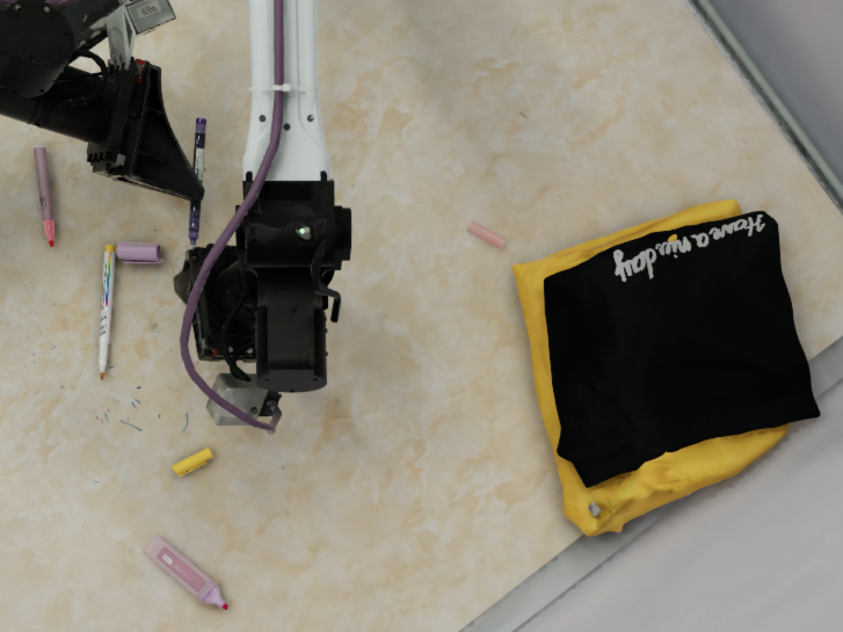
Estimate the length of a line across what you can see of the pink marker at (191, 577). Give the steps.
True size ≈ 10.1 cm
Opposite edges: (149, 542), (227, 608)
Size in pixels = √((227 − 149)² + (608 − 542)²) = 102 px
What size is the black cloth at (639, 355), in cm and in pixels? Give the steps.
True size ≈ 25.8 cm
Opposite edges: (551, 375), (794, 320)
Size in pixels = √((794 − 551)² + (375 − 320)²) = 249 px
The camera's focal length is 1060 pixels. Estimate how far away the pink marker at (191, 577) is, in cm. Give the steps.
Distance = focal length × true size ÷ size in pixels = 1060 × 10.1 ÷ 102 = 105.0 cm
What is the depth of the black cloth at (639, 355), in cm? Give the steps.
Distance = focal length × true size ÷ size in pixels = 1060 × 25.8 ÷ 249 = 109.8 cm
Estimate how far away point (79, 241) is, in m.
1.069
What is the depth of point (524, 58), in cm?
110.5
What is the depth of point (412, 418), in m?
1.089
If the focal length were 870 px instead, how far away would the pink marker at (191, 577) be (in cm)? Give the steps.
Distance = focal length × true size ÷ size in pixels = 870 × 10.1 ÷ 102 = 86.1 cm
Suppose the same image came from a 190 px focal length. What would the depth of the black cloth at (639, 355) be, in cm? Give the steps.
Distance = focal length × true size ÷ size in pixels = 190 × 25.8 ÷ 249 = 19.7 cm
